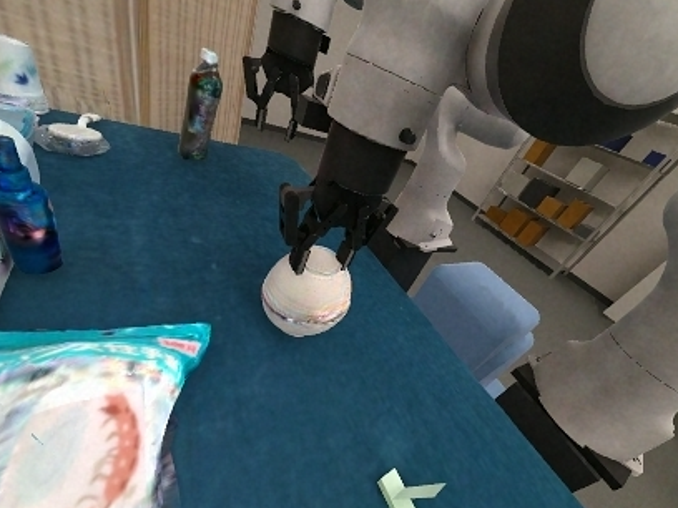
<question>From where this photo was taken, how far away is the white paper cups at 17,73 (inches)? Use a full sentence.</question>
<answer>The distance from the camera to the white paper cups at 17,73 comes out to 22.0 in.</answer>
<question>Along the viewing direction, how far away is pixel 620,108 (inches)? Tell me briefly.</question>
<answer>The depth of pixel 620,108 is 4.5 in.</answer>
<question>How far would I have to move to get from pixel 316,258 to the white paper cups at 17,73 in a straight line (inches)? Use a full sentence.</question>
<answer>The distance of pixel 316,258 from the white paper cups at 17,73 is about 28.0 in.</answer>
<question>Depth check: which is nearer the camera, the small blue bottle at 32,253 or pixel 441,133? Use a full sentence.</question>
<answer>Of pixel 441,133 and the small blue bottle at 32,253, the one nearer the lens is the small blue bottle at 32,253.</answer>
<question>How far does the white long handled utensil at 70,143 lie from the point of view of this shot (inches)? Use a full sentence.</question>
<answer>From where the picture was taken, the white long handled utensil at 70,143 is about 20.2 in away.</answer>
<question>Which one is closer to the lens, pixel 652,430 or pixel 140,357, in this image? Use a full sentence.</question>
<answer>Comparing how far pixel 652,430 and pixel 140,357 are from the camera, the nearer is pixel 140,357.</answer>
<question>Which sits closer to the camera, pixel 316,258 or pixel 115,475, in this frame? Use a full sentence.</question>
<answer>Of pixel 316,258 and pixel 115,475, the one in front from the camera's view is pixel 115,475.</answer>
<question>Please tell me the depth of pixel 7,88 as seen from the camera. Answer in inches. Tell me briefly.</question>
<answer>The distance between the lens and pixel 7,88 is 22.3 in.</answer>
